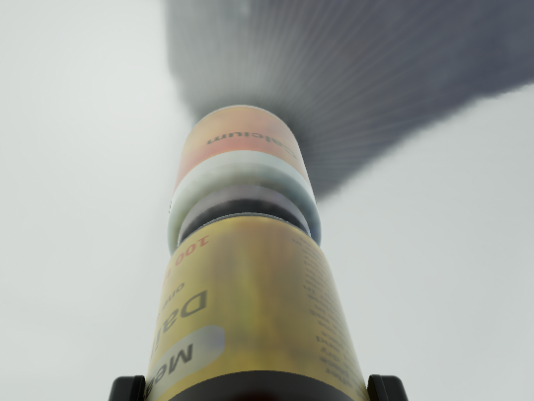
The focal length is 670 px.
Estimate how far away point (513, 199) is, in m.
0.297
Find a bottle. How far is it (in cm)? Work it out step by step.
Position in the image: (214, 150)
Edges: (174, 182), (307, 174)
Apparent size = √((307 − 174)² + (182 − 174)²) = 133 px
True size ≈ 4.5 cm
Depth = focal length × true size / apparent size = 670 × 4.5 / 133 = 22.7 cm
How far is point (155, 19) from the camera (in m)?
0.260
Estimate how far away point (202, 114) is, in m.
0.277
